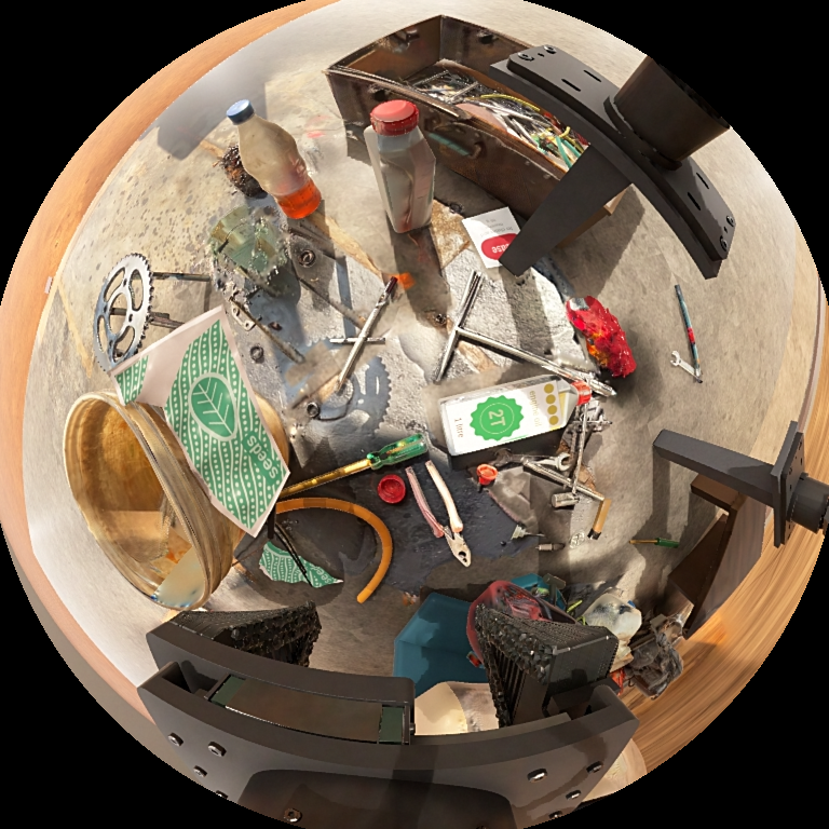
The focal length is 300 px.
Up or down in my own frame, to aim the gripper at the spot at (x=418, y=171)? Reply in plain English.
For pointing at the spot at (x=418, y=171), the required vertical shift in the gripper frame is up.
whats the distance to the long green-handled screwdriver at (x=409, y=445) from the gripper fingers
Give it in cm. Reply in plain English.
Measured from the fingertips, the long green-handled screwdriver at (x=409, y=445) is 31.3 cm away.
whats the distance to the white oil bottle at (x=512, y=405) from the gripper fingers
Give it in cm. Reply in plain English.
Measured from the fingertips, the white oil bottle at (x=512, y=405) is 32.5 cm away.
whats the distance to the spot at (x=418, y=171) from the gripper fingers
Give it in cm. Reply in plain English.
Measured from the fingertips, the spot at (x=418, y=171) is 38.3 cm away.
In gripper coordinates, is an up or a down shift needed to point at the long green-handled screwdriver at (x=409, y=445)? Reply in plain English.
To aim directly at the long green-handled screwdriver at (x=409, y=445), the end effector must shift, in its own frame, up.
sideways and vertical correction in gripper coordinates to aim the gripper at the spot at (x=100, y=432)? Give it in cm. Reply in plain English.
Aligning the claw with the spot at (x=100, y=432) in the end effector's frame takes 40.0 cm to the left and 8.8 cm up.
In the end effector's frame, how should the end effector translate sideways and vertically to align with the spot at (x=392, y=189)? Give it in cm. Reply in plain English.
In the gripper's frame, pointing the fingers straight at the spot at (x=392, y=189) calls for a shift of 1.7 cm to the left and 37.1 cm up.
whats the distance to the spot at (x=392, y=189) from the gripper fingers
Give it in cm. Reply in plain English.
Measured from the fingertips, the spot at (x=392, y=189) is 38.7 cm away.
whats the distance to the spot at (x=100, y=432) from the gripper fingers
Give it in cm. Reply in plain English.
Measured from the fingertips, the spot at (x=100, y=432) is 42.1 cm away.
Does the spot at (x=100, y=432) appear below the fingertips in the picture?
No.
